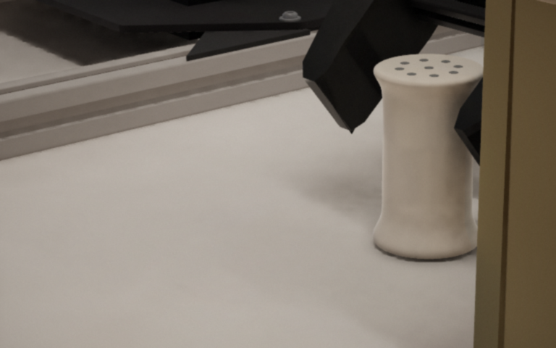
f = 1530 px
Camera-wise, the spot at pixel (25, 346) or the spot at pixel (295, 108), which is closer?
The spot at pixel (25, 346)
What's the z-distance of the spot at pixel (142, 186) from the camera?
0.472 meters
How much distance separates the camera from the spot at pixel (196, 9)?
0.589 meters
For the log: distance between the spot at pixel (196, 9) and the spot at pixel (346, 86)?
0.164 meters
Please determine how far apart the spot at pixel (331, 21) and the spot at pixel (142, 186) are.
0.081 meters
